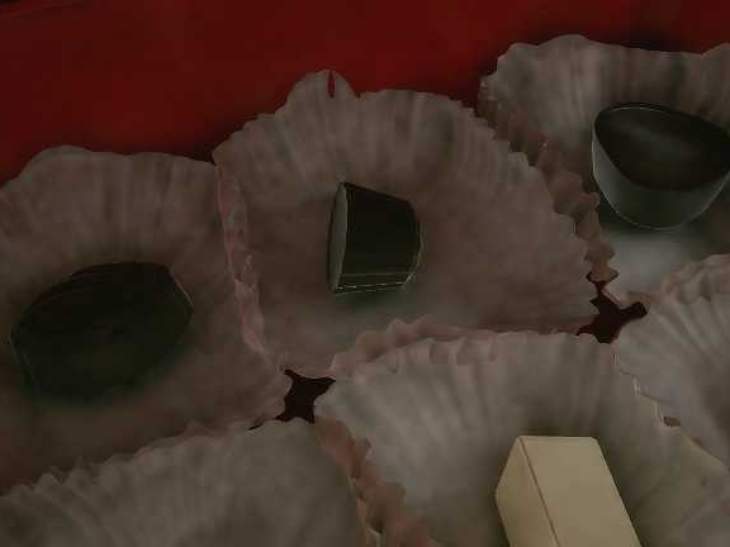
- Estimate the camera's range to the dark brown chocolate at 90,338. (Unit: centimeters)
- About 18.5 cm.
- Range to point 114,32? (Unit: centimeters)
- About 19.5 cm.
- Tell me the distance between the camera and point 679,388. (Unit: centimeters)
- About 19.7 cm.
